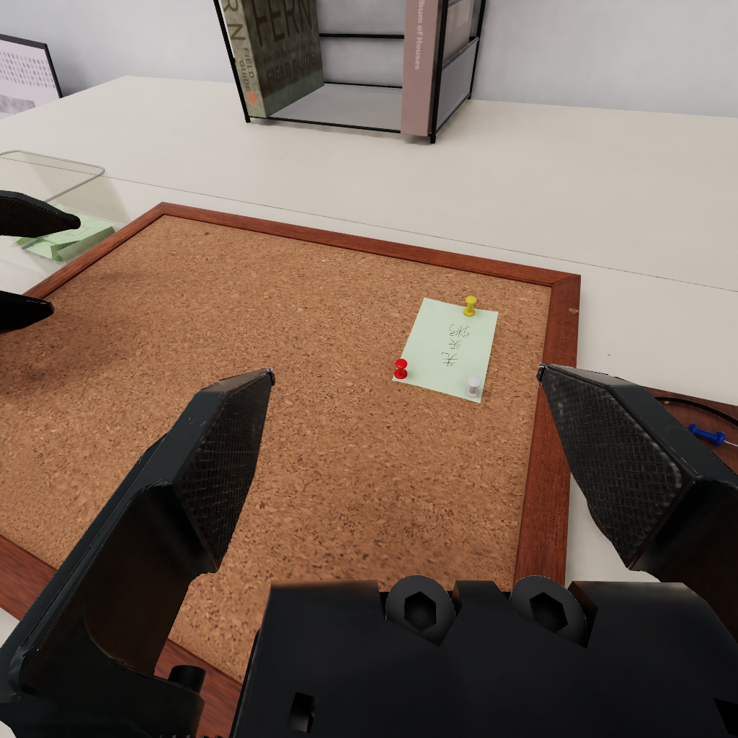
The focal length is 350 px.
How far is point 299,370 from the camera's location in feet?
0.696

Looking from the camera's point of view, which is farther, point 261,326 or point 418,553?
point 261,326

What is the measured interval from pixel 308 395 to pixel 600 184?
0.388 meters

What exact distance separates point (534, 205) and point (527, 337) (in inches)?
7.98

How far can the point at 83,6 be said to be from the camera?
70.3 centimetres

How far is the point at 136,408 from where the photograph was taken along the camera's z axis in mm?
201

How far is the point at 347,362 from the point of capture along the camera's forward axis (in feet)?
0.704

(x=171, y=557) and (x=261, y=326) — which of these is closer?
(x=171, y=557)

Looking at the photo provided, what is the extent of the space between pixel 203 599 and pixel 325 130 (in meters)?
0.574

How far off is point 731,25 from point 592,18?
154mm

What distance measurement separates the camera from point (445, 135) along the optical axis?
1.546 feet

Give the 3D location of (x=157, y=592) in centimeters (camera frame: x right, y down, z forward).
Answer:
(-3.7, 3.9, 6.0)

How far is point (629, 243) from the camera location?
0.301 meters

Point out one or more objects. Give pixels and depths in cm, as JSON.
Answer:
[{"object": "green note", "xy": [446, 348], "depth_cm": 21.6}, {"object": "black framed shelf", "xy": [384, 101], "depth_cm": 54.4}, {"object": "dark green book", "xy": [265, 45], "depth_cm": 47.7}]

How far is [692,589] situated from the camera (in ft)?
0.202

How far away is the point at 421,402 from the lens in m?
0.194

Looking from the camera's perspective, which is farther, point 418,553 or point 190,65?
point 190,65

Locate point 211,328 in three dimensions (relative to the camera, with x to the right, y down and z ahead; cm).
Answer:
(-10.9, -2.8, 24.0)
